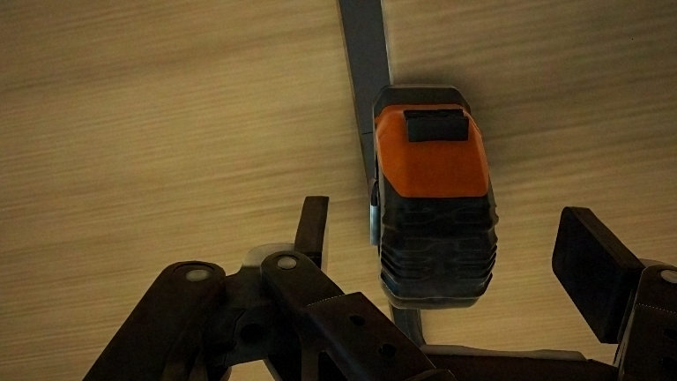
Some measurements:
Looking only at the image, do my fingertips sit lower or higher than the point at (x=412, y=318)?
Higher
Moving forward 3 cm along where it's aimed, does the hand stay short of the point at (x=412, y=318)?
Yes
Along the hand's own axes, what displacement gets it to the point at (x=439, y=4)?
0.2 in right, 2.4 in up, 2.2 in forward
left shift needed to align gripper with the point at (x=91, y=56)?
Yes
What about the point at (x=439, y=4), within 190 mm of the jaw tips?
Yes
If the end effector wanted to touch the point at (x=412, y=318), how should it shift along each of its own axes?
0.1 in right, 3.0 in down, 2.0 in forward
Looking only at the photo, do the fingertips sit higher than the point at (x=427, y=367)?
Yes
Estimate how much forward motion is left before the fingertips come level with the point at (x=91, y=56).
2.1 in
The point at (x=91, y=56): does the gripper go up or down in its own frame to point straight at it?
Up
